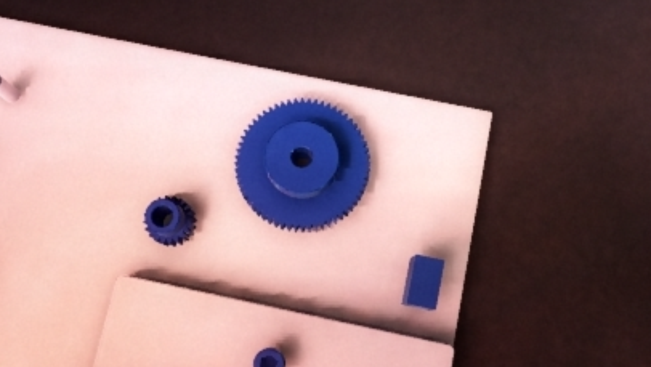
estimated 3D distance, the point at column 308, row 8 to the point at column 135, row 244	0.146 metres
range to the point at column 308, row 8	0.313 metres
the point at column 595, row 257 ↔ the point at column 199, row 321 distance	0.185 metres
